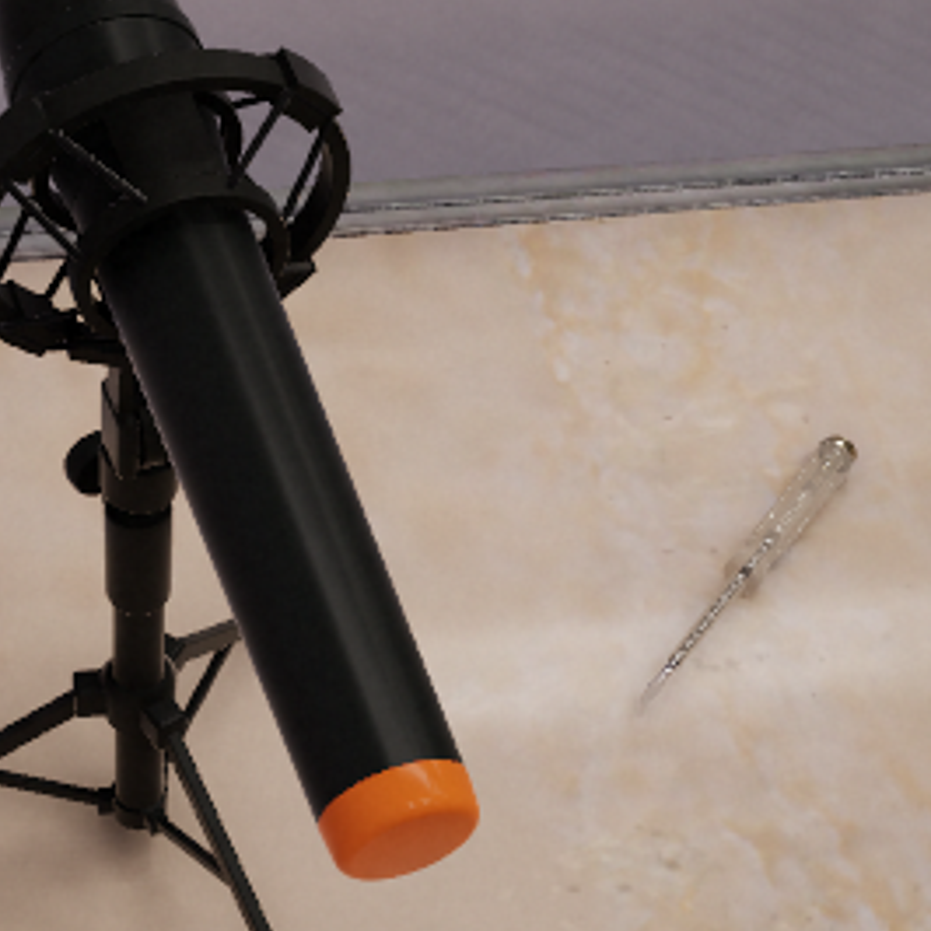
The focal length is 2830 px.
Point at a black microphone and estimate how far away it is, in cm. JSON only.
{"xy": [194, 295], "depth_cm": 63.0}
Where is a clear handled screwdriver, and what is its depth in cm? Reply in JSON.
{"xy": [806, 505], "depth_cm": 97.2}
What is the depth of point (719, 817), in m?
0.900
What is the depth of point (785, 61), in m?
1.145
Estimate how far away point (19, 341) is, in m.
0.677
